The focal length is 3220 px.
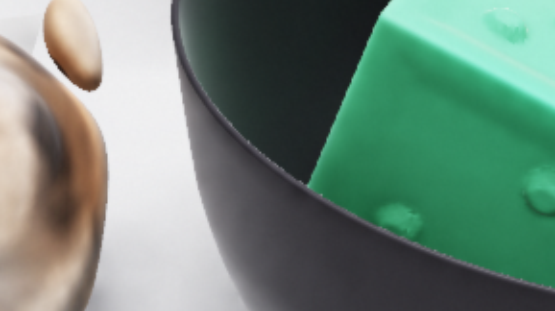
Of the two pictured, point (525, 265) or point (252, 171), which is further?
point (525, 265)

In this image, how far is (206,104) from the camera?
500 millimetres

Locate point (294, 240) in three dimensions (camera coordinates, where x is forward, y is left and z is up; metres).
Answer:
(0.488, -0.003, -0.013)

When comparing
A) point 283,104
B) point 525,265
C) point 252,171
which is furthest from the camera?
point 283,104

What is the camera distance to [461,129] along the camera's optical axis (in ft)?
1.73

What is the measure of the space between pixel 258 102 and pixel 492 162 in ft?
0.19

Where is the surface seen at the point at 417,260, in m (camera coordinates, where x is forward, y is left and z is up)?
(0.469, -0.020, -0.015)

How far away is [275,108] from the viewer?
1.888 feet

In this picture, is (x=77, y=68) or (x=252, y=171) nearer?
(x=252, y=171)

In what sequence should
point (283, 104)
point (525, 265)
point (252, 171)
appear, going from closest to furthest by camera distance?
point (252, 171), point (525, 265), point (283, 104)

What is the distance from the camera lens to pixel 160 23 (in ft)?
2.18

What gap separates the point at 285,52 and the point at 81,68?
0.128 ft

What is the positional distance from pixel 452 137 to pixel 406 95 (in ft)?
0.03

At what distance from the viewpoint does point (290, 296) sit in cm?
49.8

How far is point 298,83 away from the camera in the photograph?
58.2 cm

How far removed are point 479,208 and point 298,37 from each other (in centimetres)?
6.5

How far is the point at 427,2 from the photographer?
1.728 feet

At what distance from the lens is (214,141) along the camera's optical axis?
502 millimetres

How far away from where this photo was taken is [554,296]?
461 millimetres

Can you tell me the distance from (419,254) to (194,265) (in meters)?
0.12

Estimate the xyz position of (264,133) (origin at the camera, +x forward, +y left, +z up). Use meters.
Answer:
(0.571, 0.002, 0.004)
